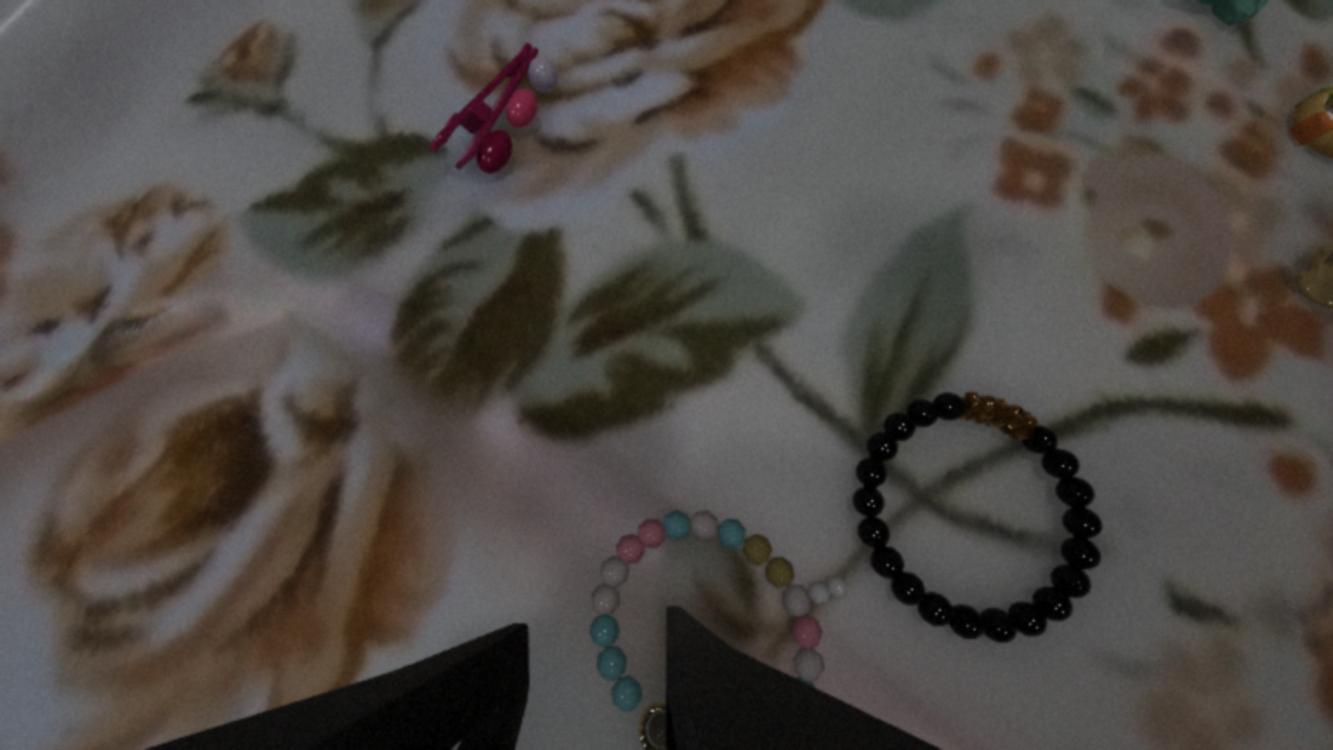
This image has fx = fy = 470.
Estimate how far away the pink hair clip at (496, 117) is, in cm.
15.7
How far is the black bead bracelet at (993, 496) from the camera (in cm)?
12.5
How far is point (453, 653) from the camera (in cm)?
6.6
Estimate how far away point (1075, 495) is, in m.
0.121
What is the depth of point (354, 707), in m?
0.046
